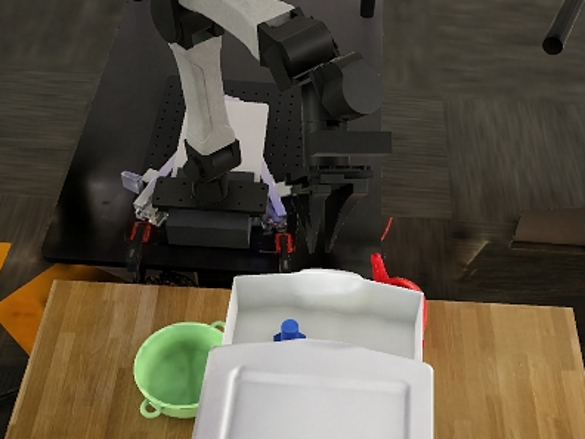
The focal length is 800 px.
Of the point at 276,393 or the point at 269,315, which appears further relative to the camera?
the point at 269,315

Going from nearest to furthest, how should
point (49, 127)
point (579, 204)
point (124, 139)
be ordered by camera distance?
point (124, 139) < point (579, 204) < point (49, 127)

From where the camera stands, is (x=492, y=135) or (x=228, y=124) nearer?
(x=228, y=124)

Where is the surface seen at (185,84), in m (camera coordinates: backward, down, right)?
(-1.240, -0.203, -0.161)

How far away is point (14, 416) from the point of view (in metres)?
1.241

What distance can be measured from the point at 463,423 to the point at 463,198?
4.539 ft

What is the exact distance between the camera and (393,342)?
1.070m

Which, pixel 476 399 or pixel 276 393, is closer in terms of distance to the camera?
pixel 276 393

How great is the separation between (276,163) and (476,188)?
1167 mm

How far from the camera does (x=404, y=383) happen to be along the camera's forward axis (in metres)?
0.932

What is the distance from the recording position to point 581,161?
104.46 inches

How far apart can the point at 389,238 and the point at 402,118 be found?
55.0cm

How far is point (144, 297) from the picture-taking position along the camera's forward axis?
1388 mm

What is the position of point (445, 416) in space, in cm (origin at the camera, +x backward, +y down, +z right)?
(-124.2, 31.2, 24.2)

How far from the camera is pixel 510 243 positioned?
2.412m

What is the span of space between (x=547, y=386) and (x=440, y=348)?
0.608 ft

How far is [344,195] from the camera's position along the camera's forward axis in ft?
3.189

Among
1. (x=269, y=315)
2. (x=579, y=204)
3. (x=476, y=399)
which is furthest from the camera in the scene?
(x=579, y=204)

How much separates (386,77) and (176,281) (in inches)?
64.72

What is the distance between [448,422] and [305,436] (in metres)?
0.421

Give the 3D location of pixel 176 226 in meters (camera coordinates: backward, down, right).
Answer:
(-1.400, 0.013, -0.198)

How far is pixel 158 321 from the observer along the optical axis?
135.6cm

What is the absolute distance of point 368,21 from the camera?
6.273 ft
